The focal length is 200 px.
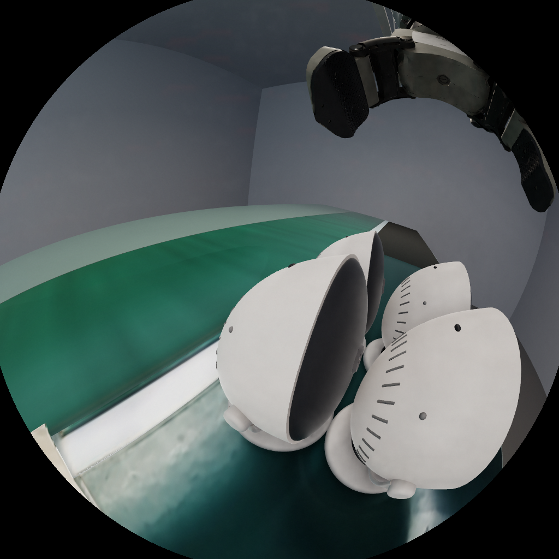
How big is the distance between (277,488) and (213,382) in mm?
115

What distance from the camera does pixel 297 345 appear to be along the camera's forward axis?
6.4cm

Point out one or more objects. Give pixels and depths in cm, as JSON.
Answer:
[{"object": "white dome", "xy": [446, 400], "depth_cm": 4.9}]

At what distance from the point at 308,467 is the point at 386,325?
5.84 inches

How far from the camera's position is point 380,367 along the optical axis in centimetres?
9.5

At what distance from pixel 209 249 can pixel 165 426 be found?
1.431 ft

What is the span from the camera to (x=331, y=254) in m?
0.184

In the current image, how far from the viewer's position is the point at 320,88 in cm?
6.5

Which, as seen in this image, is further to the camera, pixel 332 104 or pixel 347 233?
pixel 347 233

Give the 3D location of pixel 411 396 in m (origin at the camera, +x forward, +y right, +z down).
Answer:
(0.063, 0.056, 0.050)

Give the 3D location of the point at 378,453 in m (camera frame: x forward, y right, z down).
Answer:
(0.062, 0.047, 0.083)

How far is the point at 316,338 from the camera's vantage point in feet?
0.214

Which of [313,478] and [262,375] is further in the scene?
[313,478]

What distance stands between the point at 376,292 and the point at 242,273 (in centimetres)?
28.0

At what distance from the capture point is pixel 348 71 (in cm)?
6.1

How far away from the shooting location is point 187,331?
0.751 feet

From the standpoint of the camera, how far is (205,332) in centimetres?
23.3

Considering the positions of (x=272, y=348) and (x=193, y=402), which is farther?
(x=193, y=402)
